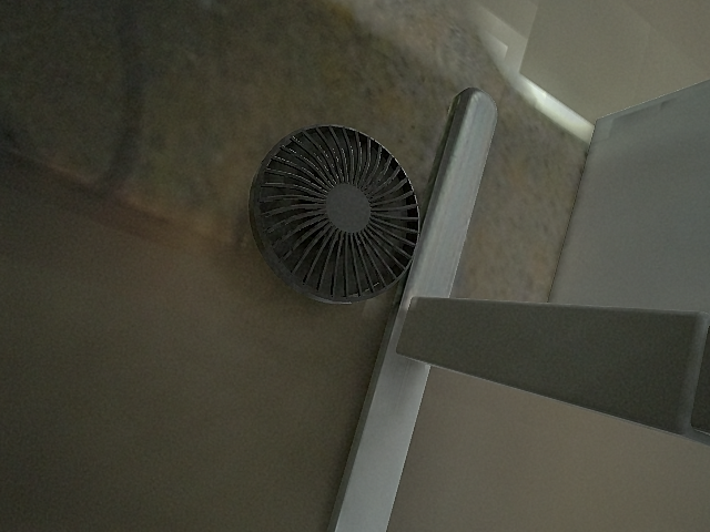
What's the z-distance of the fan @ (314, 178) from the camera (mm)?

Relative to the camera, the fan @ (314, 178) sits at a depth of 513 mm.

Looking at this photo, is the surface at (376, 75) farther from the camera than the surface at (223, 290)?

yes

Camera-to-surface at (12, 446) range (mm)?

Along the camera's viewing axis, the surface at (12, 446) is 466 mm out.

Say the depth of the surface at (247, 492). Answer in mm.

The surface at (247, 492) is at a depth of 559 mm.

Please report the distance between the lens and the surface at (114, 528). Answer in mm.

Seen from the camera, the surface at (114, 528) lies at a depth of 501 mm.

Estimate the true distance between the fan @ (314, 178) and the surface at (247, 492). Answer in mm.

As the crow flies, the fan @ (314, 178) to the surface at (247, 492) is 374 mm.

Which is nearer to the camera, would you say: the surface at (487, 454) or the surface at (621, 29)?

Depth-wise, of the surface at (487, 454) and the surface at (621, 29), the nearer is the surface at (487, 454).

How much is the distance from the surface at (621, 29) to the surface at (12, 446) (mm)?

The segment joining the surface at (621, 29) and the surface at (12, 446) has a length of 1091 mm.

